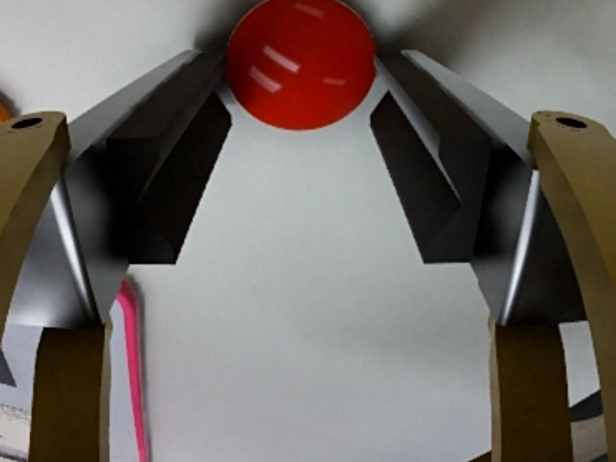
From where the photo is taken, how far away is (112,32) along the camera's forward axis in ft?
0.388

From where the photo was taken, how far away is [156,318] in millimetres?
207

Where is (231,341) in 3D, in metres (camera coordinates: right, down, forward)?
(-0.035, 0.050, 0.220)

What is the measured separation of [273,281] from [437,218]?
12.4 cm

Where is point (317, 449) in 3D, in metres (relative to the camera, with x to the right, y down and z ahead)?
(0.006, 0.151, 0.319)

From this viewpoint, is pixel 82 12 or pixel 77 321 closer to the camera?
pixel 77 321

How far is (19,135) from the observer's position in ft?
0.155

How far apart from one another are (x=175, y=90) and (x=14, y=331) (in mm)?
185

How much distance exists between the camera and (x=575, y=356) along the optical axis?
0.244 meters

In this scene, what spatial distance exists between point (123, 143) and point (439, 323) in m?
0.180

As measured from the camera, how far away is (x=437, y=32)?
0.120 meters

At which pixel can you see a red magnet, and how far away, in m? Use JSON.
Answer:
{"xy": [311, 63], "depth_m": 0.114}

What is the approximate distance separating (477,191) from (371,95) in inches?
2.97

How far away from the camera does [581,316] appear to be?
6.0cm

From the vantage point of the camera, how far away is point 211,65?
0.104 m

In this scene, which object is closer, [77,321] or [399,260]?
[77,321]

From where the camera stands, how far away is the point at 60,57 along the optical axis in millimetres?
122

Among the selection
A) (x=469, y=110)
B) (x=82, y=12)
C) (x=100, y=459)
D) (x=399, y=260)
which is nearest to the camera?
(x=100, y=459)
